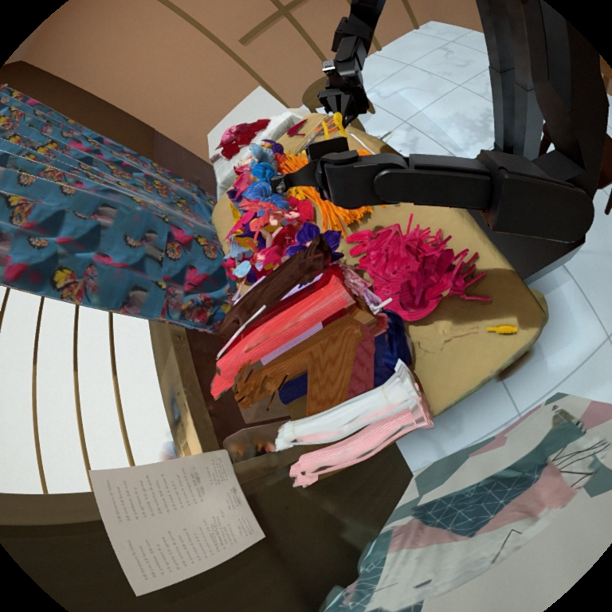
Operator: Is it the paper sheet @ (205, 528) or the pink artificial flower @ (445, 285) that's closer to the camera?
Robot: the paper sheet
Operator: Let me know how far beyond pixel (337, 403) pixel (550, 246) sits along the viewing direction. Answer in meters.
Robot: 0.20 meters
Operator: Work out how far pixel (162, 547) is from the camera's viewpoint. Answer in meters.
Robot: 0.24 meters
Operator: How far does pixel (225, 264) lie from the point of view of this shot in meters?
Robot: 0.80 meters
